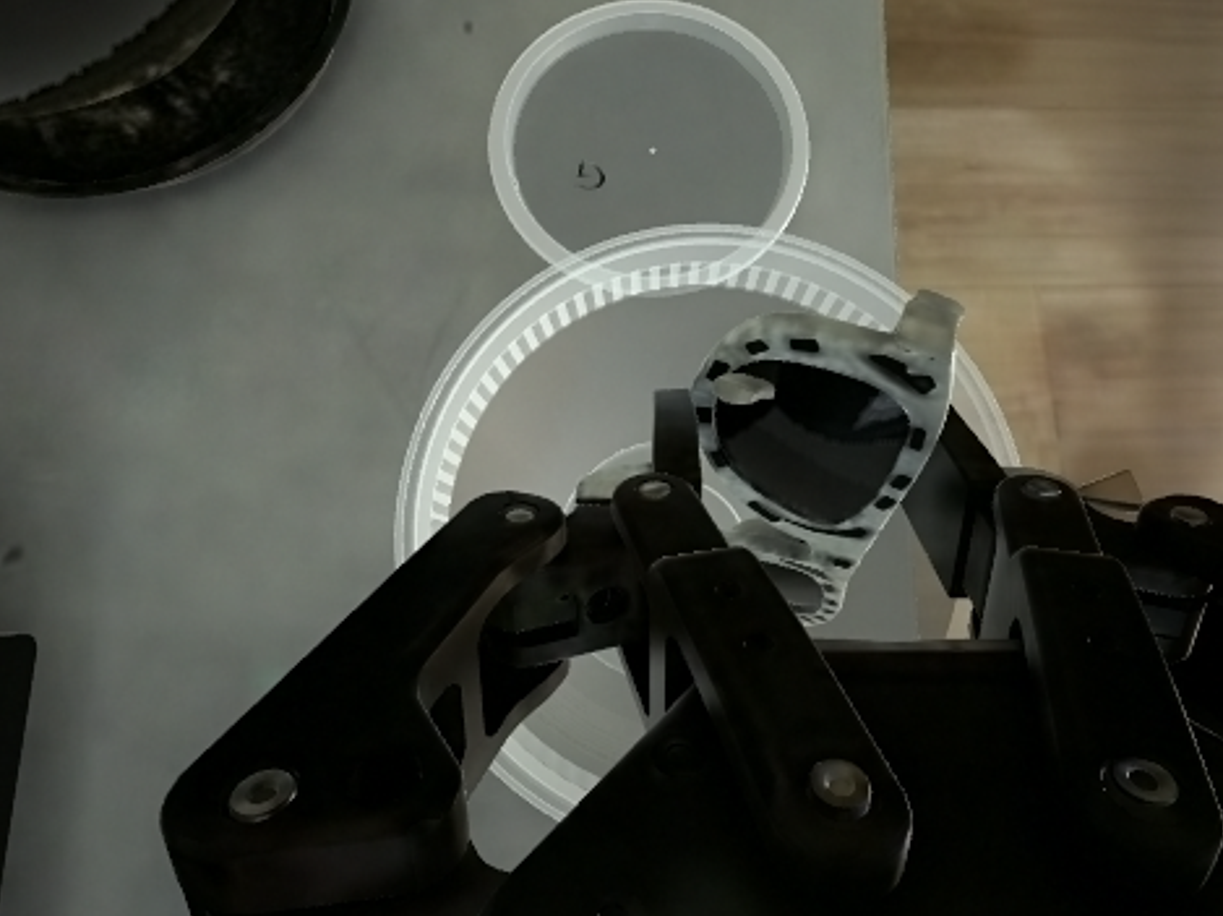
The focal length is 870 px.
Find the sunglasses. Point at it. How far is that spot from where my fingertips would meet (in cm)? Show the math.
Where the fingertips would meet: pixel (794, 432), depth ≈ 16.9 cm
Sunglasses: pixel (809, 379), depth ≈ 14.5 cm
Ahead = object depth - fingertip depth = 14.5 - 16.9 = -2.4 cm
Right of the fingertips ≈ 0.0 cm
Down from the fingertips ≈ -0.9 cm
Distance = sqrt(ahead^2 + right^2 + down^2) = sqrt((-2.4)^2 + 0.0^2 + (-0.9)^2) = 2.6 cm
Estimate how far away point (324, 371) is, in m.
0.296
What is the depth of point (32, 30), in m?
0.199
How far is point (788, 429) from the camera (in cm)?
15.3
